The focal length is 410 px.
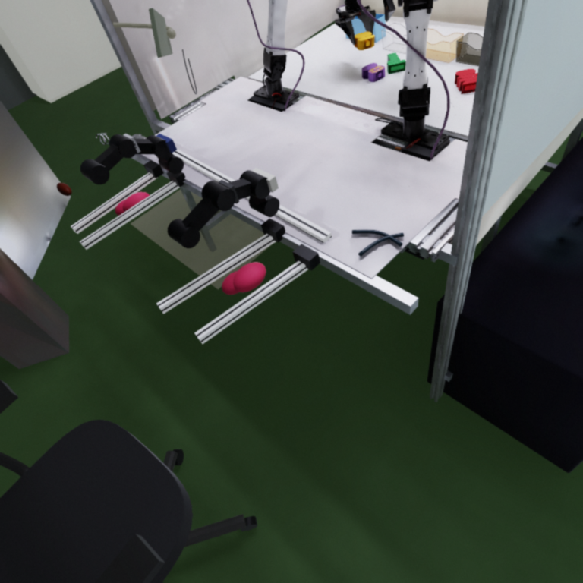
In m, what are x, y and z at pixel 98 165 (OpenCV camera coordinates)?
(-0.506, -0.331, 1.077)

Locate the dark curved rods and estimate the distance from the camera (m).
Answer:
(366, 231), 1.004 m

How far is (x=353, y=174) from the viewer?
1.176 m

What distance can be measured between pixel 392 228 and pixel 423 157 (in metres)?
0.304

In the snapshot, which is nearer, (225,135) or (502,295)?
(502,295)

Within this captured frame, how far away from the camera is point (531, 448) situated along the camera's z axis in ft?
4.349

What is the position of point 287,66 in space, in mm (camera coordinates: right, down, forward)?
(-18, -959, 1754)

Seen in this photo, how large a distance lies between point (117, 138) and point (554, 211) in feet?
4.420

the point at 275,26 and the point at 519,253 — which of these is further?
the point at 275,26

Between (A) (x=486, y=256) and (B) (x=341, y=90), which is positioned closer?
(A) (x=486, y=256)

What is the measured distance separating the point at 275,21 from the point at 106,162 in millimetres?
753

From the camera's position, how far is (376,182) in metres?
1.135

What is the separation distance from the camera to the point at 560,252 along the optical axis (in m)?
1.205

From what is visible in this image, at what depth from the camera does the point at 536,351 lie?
1.029m

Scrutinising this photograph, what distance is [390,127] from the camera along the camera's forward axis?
4.158 feet

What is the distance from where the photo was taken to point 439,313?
120.1 cm

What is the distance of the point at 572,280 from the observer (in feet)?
3.733

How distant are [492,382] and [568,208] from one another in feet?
1.999
